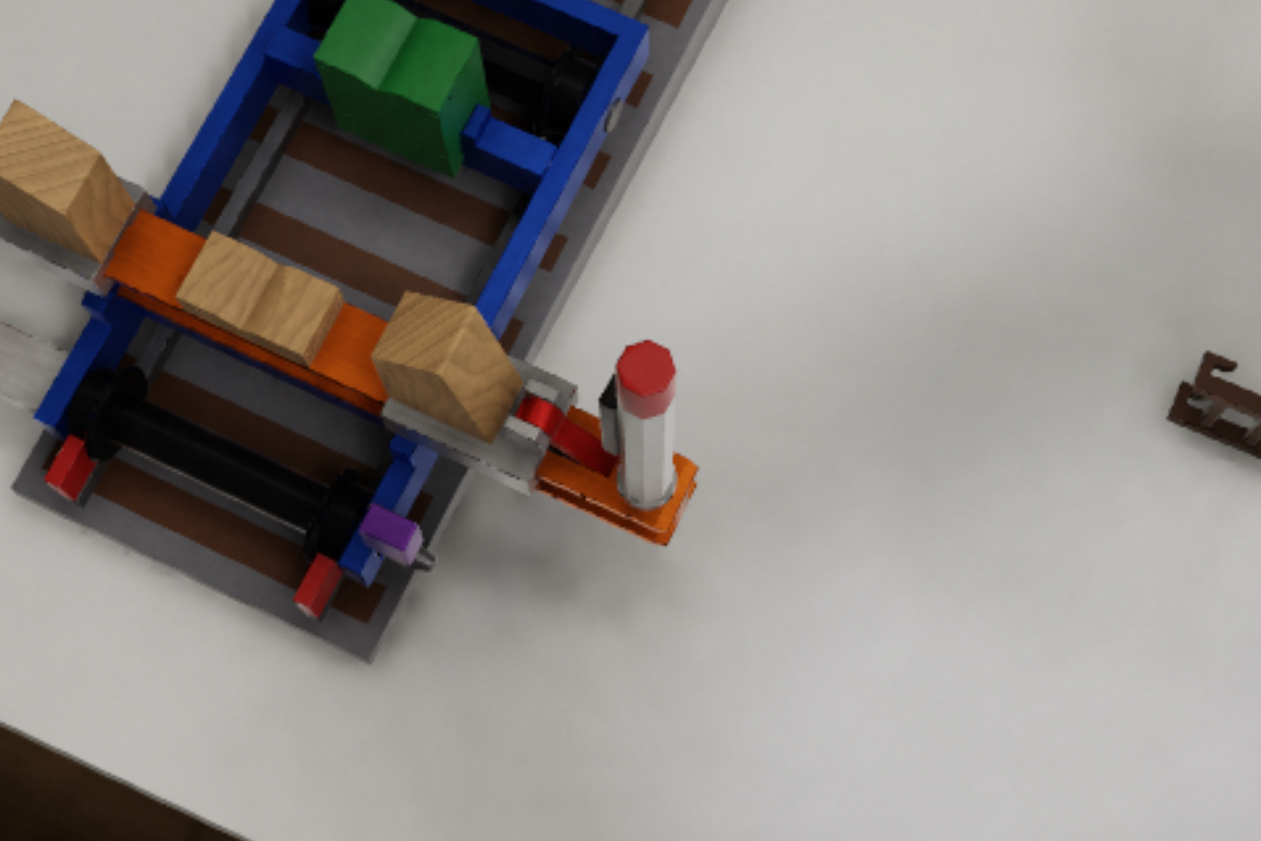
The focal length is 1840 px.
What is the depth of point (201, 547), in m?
0.61
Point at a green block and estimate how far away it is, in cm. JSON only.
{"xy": [365, 56], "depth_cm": 57.5}
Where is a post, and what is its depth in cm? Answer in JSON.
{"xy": [645, 431], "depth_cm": 47.7}
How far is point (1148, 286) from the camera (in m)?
0.65
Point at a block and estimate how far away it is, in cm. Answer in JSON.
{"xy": [462, 367], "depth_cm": 51.4}
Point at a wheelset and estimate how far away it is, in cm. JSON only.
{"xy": [112, 409], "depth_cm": 59.2}
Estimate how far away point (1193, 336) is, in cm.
64.5
